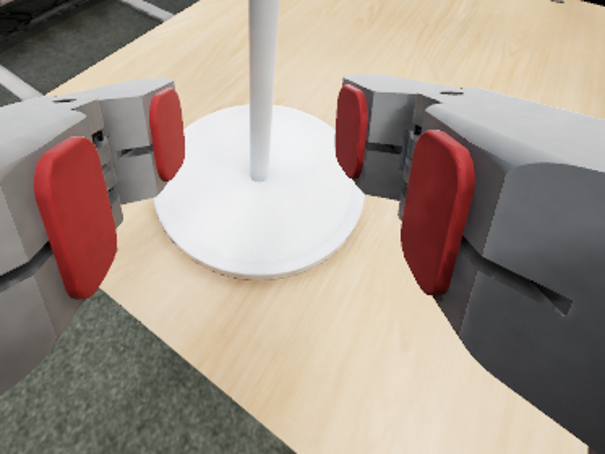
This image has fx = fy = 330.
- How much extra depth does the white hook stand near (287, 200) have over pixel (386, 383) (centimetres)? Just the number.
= 4.8
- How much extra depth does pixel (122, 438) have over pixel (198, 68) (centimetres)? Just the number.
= 32.3
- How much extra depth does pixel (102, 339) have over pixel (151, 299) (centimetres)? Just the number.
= 53.8
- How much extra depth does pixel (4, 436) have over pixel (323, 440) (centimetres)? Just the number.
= 45.6
